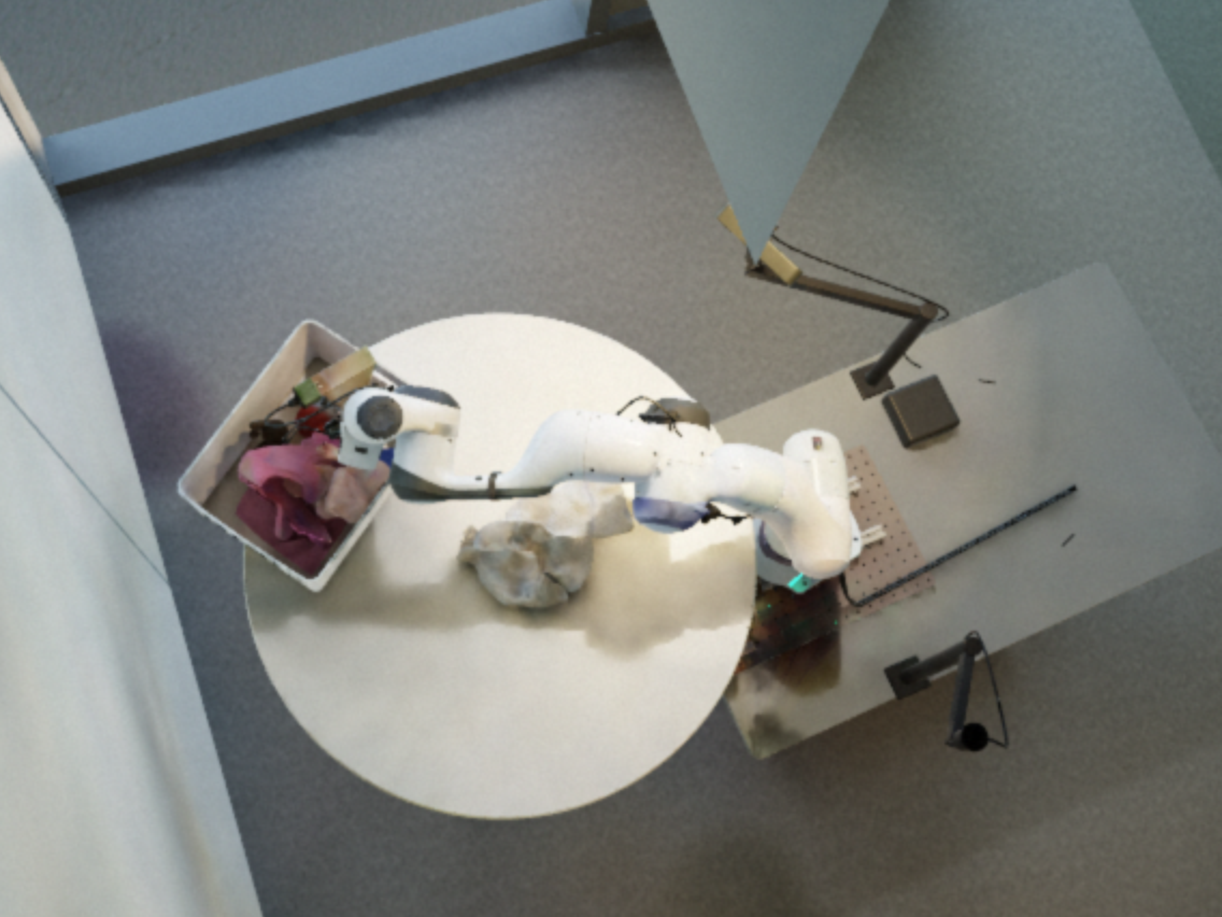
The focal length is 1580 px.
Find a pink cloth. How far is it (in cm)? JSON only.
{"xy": [297, 543], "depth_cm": 275.6}
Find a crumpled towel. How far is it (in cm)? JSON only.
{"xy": [508, 547], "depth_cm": 277.8}
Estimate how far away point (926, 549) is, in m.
3.062
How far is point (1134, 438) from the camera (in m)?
3.145
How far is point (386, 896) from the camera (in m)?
3.680
